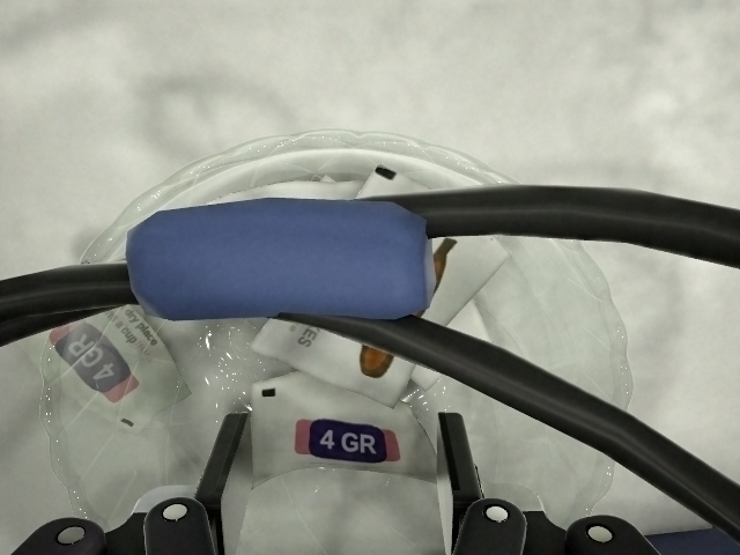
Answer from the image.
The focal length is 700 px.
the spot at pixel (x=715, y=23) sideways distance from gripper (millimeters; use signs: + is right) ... 93
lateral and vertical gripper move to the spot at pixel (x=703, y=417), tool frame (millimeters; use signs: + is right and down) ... 110, 11
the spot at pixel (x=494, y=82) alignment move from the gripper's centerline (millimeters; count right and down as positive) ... 38, -90
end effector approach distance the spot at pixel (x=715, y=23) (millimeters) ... 27
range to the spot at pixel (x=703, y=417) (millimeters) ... 217
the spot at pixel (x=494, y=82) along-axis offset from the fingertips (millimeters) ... 24
